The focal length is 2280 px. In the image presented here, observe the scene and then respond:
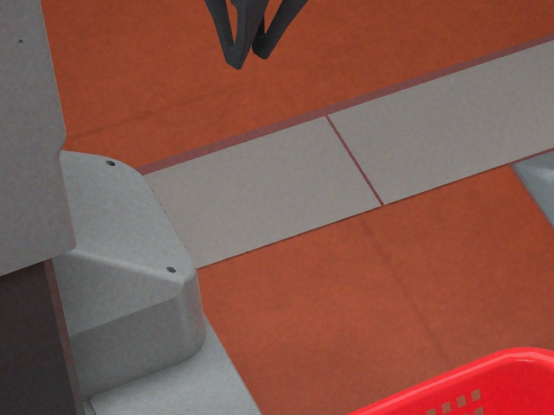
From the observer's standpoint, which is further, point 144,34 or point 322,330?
point 144,34

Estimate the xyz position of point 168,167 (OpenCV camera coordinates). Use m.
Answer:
(-0.143, -0.053, 3.005)

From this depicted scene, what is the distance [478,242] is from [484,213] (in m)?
0.051

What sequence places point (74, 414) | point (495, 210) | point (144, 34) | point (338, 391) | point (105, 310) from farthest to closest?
point (144, 34)
point (495, 210)
point (338, 391)
point (105, 310)
point (74, 414)

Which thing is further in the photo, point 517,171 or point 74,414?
point 517,171

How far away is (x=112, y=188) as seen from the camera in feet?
7.986

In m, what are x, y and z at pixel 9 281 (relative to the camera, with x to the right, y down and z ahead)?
(-0.239, 0.066, 2.030)

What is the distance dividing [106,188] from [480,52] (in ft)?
2.798

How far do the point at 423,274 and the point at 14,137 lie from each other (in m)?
1.024

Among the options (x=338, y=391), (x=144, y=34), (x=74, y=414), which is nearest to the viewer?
(x=74, y=414)

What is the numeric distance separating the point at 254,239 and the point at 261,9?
1.348m

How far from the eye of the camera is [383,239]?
2882mm

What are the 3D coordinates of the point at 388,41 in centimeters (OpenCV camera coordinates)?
(15.4, -22.9, 315.2)

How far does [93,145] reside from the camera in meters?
3.049

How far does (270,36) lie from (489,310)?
122.5 centimetres

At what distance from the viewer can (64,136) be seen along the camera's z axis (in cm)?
192.7

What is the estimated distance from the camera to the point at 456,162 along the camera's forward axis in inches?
116.68

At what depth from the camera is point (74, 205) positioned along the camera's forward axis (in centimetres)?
237.2

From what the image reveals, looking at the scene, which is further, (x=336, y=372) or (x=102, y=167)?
(x=336, y=372)

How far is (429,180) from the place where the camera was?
2.944 meters

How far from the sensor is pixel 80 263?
230.7 cm

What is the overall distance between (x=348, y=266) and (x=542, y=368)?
1.356m

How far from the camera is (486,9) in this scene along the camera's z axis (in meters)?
3.185
